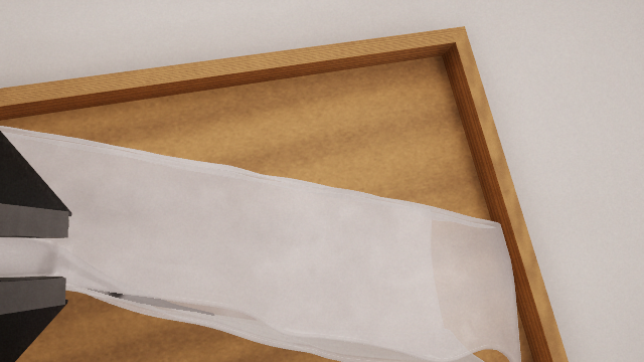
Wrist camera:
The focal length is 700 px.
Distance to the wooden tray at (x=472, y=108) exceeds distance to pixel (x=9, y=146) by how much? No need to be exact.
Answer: 22 centimeters
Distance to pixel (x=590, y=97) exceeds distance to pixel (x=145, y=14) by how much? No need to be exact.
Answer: 6 centimeters
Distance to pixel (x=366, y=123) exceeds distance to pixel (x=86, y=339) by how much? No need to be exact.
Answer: 6 centimeters
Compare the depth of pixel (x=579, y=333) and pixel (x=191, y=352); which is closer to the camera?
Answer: pixel (x=191, y=352)
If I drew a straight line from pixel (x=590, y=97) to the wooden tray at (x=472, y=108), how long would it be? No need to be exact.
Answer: 9 centimeters
